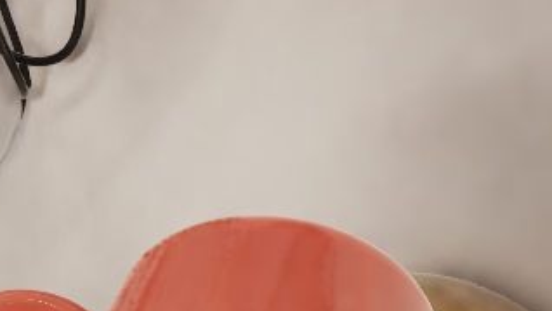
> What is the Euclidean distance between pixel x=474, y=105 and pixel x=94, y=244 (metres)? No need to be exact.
0.19
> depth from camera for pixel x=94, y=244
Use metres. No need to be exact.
0.47
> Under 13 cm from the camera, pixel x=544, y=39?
no
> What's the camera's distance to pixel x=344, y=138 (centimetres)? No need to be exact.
36
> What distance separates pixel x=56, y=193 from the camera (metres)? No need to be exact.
0.49
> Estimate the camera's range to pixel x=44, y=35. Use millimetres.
497
